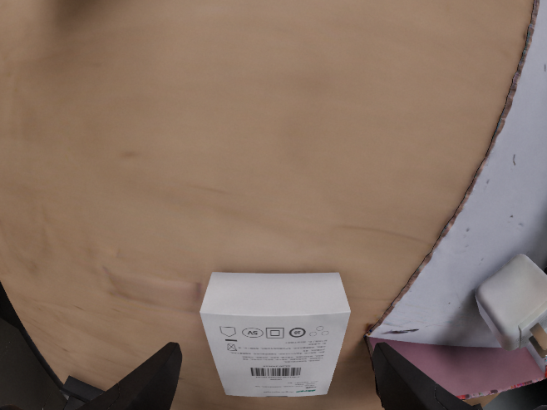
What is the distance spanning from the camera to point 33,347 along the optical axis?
90.6 cm

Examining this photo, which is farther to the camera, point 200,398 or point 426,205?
point 200,398

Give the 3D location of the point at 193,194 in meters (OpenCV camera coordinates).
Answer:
(-0.032, -0.004, 0.105)

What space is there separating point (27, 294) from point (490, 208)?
0.311 m

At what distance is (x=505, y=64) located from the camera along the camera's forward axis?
0.076 meters

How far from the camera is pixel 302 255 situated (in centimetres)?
11.6

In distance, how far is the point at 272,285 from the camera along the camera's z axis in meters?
0.112

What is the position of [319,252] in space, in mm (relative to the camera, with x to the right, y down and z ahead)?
(20, 21, 115)

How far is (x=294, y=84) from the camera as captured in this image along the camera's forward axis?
0.285 ft

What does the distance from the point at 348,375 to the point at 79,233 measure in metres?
0.192

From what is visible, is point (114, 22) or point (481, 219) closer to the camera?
point (114, 22)

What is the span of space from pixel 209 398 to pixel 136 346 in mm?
81

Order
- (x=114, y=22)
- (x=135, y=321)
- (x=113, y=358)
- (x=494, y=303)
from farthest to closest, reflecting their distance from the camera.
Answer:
(x=113, y=358)
(x=135, y=321)
(x=494, y=303)
(x=114, y=22)

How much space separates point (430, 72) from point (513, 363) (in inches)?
9.82

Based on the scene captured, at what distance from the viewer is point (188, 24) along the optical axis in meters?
0.078

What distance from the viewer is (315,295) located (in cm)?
10.5

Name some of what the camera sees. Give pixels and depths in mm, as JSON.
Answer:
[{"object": "white charger plug", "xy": [520, 299], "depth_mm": 91}, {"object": "white carton box", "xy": [299, 310], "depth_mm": 98}]

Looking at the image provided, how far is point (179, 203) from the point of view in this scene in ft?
0.350
